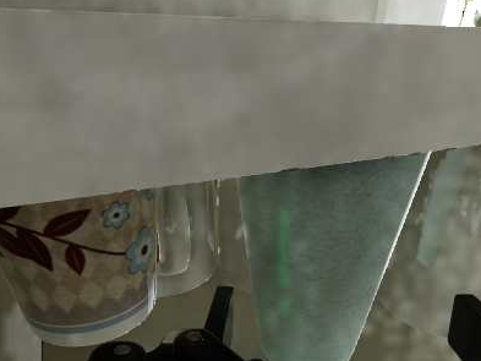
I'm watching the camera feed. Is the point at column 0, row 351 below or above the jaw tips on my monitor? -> Below.
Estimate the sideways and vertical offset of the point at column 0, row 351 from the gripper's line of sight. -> 6.4 in to the left, 1.5 in down.
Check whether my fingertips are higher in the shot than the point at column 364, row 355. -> Yes.
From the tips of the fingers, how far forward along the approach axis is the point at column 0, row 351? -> 0.6 in.
